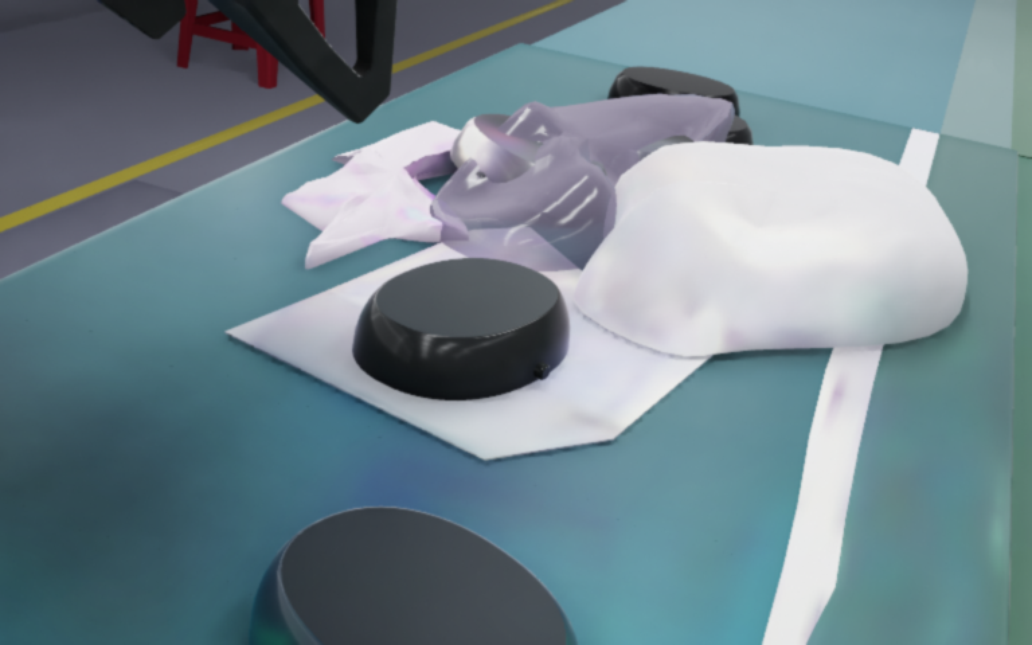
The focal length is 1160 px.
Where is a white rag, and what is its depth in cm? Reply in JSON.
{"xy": [367, 210], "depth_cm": 57.0}
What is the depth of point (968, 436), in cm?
46.2
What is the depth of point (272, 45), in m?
0.28
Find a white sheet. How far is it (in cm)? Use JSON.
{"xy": [501, 425], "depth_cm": 42.2}
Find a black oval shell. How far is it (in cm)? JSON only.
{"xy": [504, 350], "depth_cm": 43.4}
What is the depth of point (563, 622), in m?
0.30
